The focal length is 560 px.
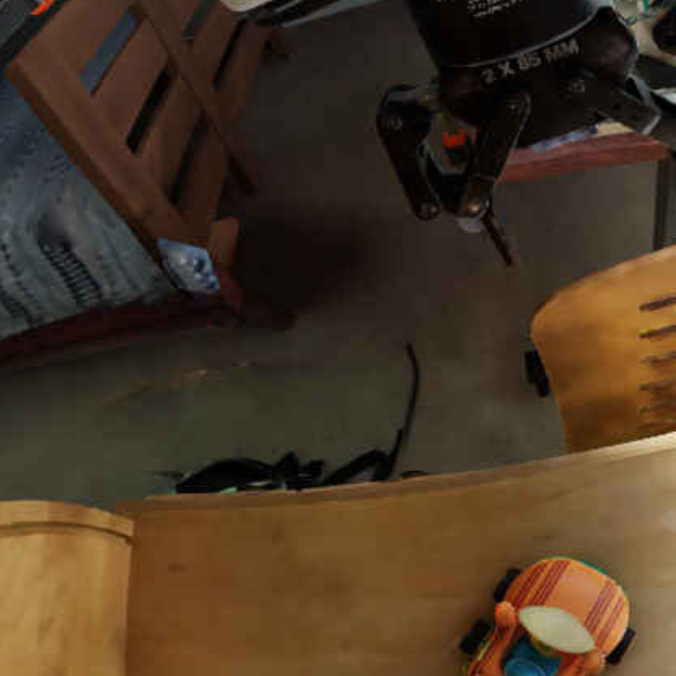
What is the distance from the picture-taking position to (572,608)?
0.287 meters

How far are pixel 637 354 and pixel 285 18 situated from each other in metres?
0.425

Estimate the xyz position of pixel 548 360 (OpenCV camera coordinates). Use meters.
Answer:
(0.184, 0.022, 0.470)

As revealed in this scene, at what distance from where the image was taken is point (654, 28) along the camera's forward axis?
6.33 inches

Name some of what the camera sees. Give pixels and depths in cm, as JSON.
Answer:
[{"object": "orange toy car", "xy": [548, 613], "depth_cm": 28.8}]

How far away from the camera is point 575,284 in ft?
1.388

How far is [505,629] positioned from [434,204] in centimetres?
25.4

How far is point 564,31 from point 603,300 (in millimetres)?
322

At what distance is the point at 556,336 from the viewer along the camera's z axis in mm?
453

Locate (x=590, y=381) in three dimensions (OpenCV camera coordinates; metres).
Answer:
(0.236, 0.045, 0.491)

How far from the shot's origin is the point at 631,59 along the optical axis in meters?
0.171

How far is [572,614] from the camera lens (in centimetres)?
28.4

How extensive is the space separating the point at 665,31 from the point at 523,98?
61mm

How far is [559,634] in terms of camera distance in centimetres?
27.5

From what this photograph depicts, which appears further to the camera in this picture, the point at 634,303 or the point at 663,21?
the point at 634,303

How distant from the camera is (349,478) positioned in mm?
1231
